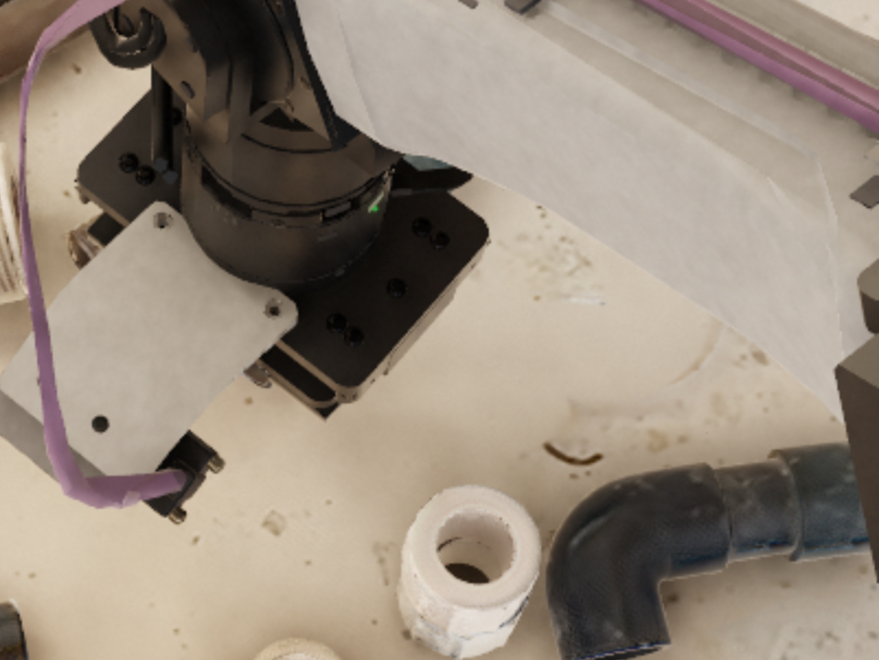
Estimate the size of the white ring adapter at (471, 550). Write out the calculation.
Real span ≈ 4.4 cm
Endpoints: (471, 484), (471, 633)
Span in pixels = 633 - 484 = 149 px
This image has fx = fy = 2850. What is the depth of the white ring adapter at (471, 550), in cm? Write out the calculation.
Depth = focal length * real span / span in pixels = 2850 * 4.4 / 149 = 84.2 cm
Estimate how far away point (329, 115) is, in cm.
63.1
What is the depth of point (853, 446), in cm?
48.3
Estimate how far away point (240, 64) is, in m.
0.64
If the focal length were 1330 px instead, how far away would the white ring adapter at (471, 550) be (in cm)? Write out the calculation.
Depth = focal length * real span / span in pixels = 1330 * 4.4 / 149 = 39.3 cm
